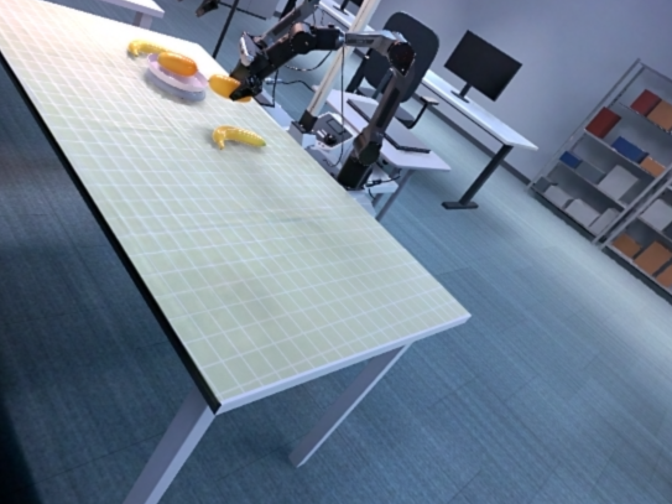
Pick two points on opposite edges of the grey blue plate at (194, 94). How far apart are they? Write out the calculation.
True size ≈ 17.5 cm
Edges: (146, 75), (205, 98)
Size in pixels = √((205 − 146)² + (98 − 75)²) = 63 px
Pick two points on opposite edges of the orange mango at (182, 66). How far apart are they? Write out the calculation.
True size ≈ 11.3 cm
Edges: (159, 54), (196, 73)
Size in pixels = √((196 − 159)² + (73 − 54)²) = 42 px
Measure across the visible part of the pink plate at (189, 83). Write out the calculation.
True size ≈ 18.3 cm
Edges: (147, 61), (206, 87)
Size in pixels = √((206 − 147)² + (87 − 61)²) = 64 px
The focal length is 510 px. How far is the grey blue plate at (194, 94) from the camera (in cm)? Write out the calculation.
Distance from the camera = focal length × true size / size in pixels = 510 × 17.5 / 63 = 141.7 cm
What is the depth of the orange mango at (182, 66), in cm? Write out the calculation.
Distance from the camera = focal length × true size / size in pixels = 510 × 11.3 / 42 = 137.2 cm
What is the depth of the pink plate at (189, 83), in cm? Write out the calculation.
Distance from the camera = focal length × true size / size in pixels = 510 × 18.3 / 64 = 145.8 cm
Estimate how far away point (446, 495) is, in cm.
183.0
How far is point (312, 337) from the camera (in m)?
0.902
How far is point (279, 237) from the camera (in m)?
1.115
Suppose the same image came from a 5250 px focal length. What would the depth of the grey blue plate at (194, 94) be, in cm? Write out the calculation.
Distance from the camera = focal length × true size / size in pixels = 5250 × 17.5 / 63 = 1458.3 cm
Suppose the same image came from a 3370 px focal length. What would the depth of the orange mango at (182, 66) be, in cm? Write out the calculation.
Distance from the camera = focal length × true size / size in pixels = 3370 × 11.3 / 42 = 906.7 cm
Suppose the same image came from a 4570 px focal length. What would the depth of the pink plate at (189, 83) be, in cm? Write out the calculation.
Distance from the camera = focal length × true size / size in pixels = 4570 × 18.3 / 64 = 1306.7 cm
